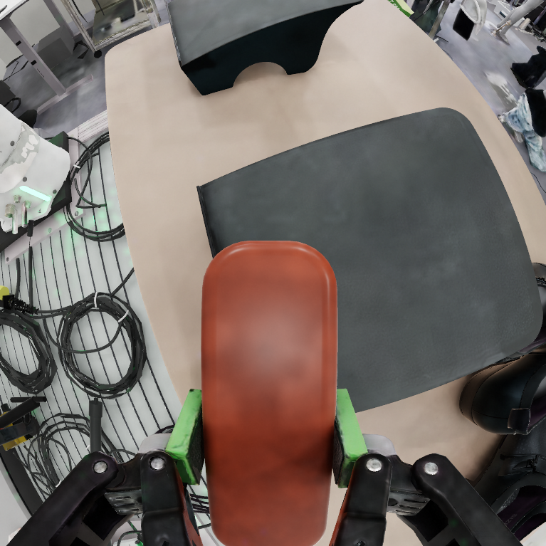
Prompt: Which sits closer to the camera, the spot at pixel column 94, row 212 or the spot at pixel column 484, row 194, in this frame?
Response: The spot at pixel column 484, row 194

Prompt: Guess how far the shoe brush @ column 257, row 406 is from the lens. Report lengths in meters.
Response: 0.091 m

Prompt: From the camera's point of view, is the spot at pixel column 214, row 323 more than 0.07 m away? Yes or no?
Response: Yes

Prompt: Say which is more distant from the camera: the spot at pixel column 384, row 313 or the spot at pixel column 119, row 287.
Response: The spot at pixel column 119, row 287

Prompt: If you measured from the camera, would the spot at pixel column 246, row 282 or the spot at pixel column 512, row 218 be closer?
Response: The spot at pixel column 246, row 282

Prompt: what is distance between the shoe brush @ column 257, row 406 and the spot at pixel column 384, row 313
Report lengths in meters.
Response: 0.131 m

